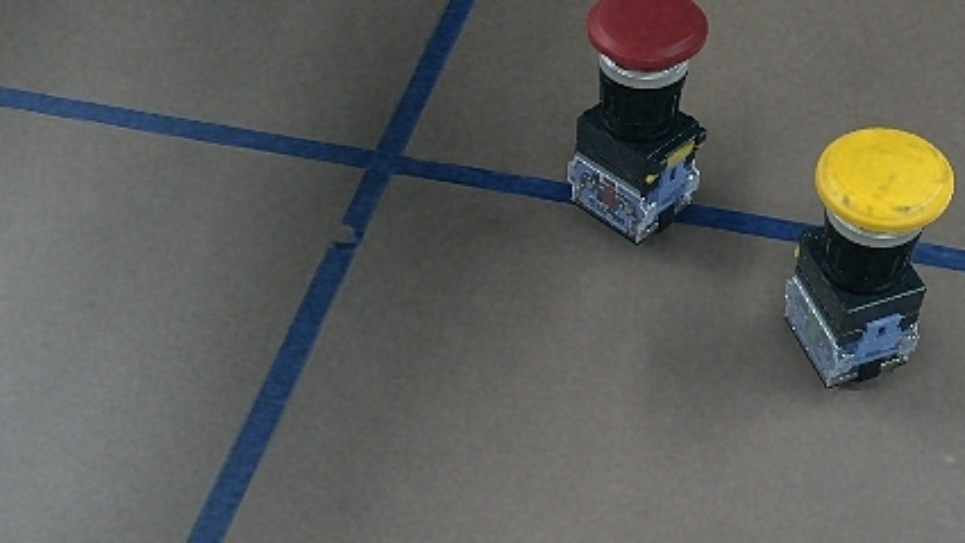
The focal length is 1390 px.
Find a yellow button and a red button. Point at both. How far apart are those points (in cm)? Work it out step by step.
Yellow button: at (866, 196), depth: about 38.7 cm
Red button: at (643, 62), depth: about 42.6 cm
Difference in the image plane: about 7.6 cm
Depth difference = 42.6 - 38.7 = 3.9 cm
Total distance = sqrt(difference in the image plane^2 + depth difference^2) = sqrt(7.6^2 + 3.9^2) = 8.5 cm
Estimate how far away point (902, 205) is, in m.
0.39
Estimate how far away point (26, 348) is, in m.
0.47
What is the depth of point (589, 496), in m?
0.43
